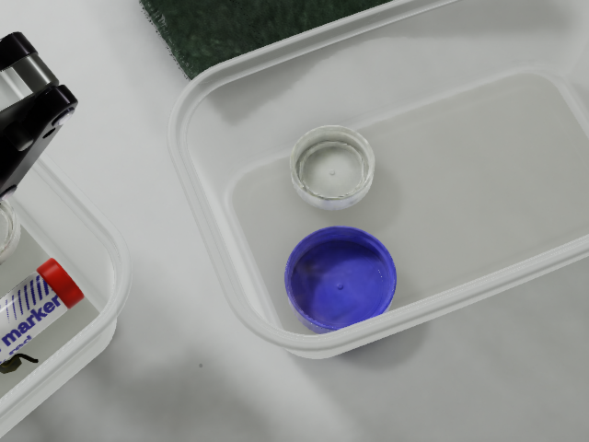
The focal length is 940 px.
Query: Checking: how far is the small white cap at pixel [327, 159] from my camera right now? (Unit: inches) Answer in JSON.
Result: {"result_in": 14.4}
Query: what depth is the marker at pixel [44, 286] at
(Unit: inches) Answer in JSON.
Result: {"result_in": 13.0}
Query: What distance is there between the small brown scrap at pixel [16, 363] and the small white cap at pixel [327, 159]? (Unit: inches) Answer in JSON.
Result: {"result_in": 5.4}
